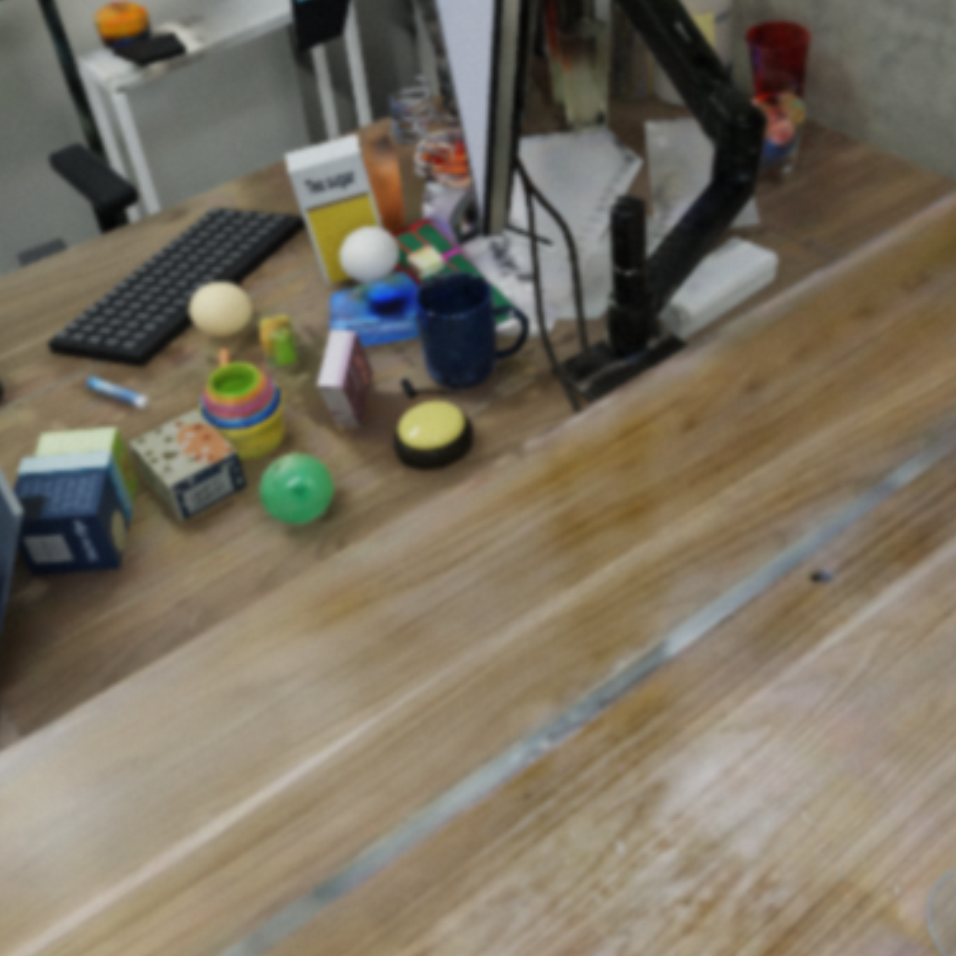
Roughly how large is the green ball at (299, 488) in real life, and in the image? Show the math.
True span ~ 6.9 cm
Opposite edges: (259, 488), (332, 488)
Apparent span = 332 - 259 = 73 px
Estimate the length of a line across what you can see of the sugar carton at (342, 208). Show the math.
True span ~ 8.2 cm
Opposite edges: (305, 219), (373, 200)
Apparent span = sqrt((373 - 305)**2 + (219 - 200)**2) = 71 px
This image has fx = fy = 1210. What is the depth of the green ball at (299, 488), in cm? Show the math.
Depth = focal length * true span / apparent span = 1210 * 6.9 / 73 = 114.4 cm
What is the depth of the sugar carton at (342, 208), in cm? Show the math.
Depth = focal length * true span / apparent span = 1210 * 8.2 / 71 = 139.7 cm
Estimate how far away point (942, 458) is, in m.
1.071
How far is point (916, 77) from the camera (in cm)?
146.8
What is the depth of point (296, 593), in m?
1.042
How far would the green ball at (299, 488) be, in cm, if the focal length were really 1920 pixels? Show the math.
Depth = focal length * true span / apparent span = 1920 * 6.9 / 73 = 181.5 cm
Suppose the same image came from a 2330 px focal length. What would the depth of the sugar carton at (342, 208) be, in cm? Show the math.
Depth = focal length * true span / apparent span = 2330 * 8.2 / 71 = 269.1 cm
